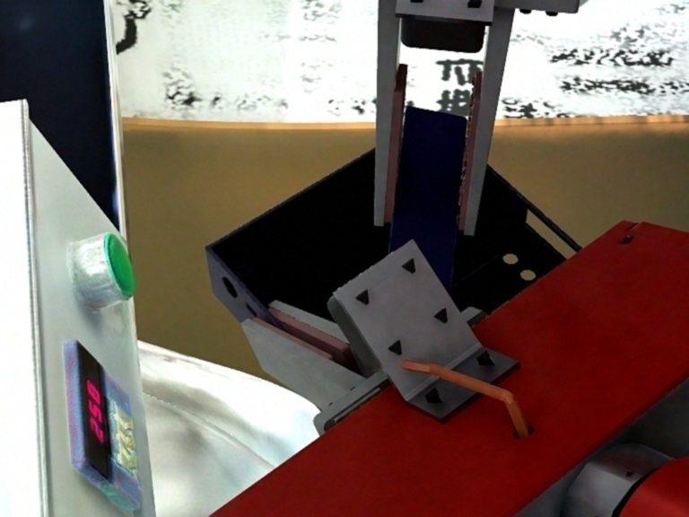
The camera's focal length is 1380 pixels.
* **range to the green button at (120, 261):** 552 mm
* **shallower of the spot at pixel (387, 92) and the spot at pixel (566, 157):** The spot at pixel (387, 92)
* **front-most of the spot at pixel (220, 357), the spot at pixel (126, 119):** The spot at pixel (126, 119)
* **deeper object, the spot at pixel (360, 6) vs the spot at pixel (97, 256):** The spot at pixel (360, 6)
